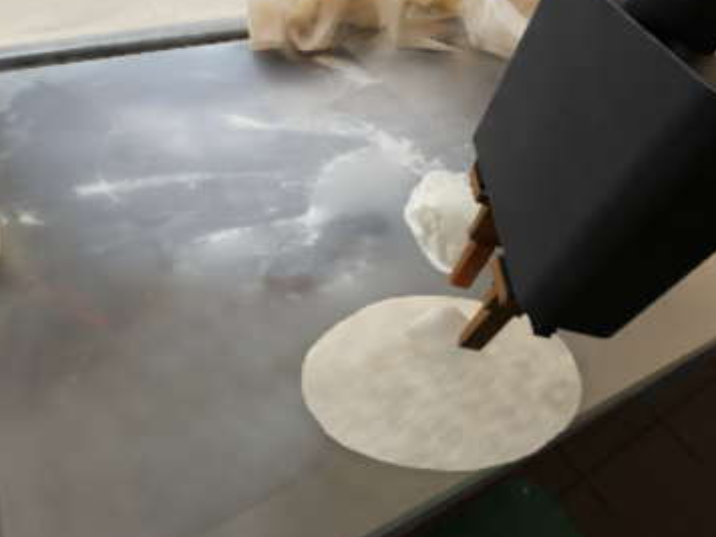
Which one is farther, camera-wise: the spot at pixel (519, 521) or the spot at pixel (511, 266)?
Depth comparison of the spot at pixel (519, 521) and the spot at pixel (511, 266): the farther is the spot at pixel (519, 521).
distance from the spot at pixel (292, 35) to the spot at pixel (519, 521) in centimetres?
The spot at pixel (292, 35) and the spot at pixel (519, 521) sit about 85.3 centimeters from each other.
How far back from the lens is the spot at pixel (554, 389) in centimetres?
The camera sees the spot at pixel (554, 389) at a depth of 28.8 centimeters.
